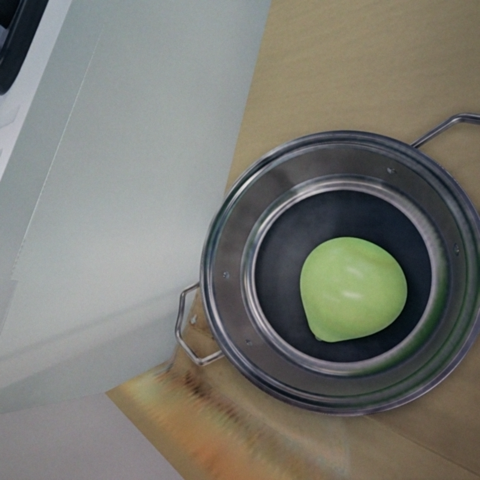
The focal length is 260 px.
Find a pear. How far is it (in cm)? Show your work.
Pixel: (346, 285)
Edges: (302, 299), (403, 274)
Size in the image = sqrt((403 - 302)^2 + (299 - 274)^2) = 104 px
Real size ≈ 3.3 cm
Distance = focal length * real size / size in the image = 260 * 3.3 / 104 = 8.2 cm
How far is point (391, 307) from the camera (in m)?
0.08
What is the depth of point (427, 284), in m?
0.10
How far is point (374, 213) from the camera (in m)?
0.11
